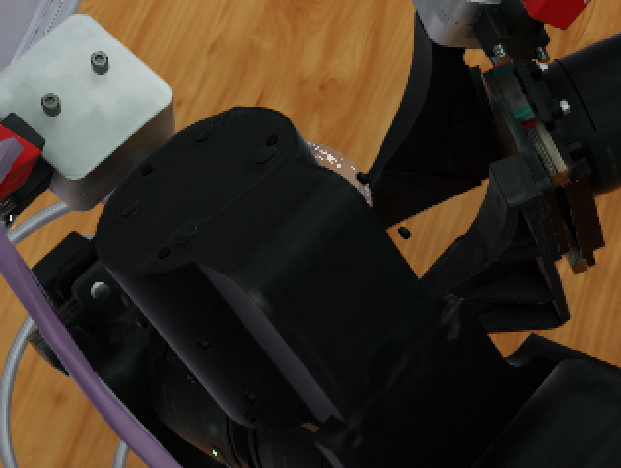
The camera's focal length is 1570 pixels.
The depth of the spot at (365,415) is 374 millimeters.
The real-world distance between the spot at (280,125) and the spot at (172,50) is approximately 630 millimeters.
Between the spot at (501,295) and the spot at (580,324), the one that lies farther from the camera is the spot at (580,324).
The spot at (434,172) is at a depth of 670 millimeters.
Measured from the camera, the spot at (190,166) is 390 millimeters away.
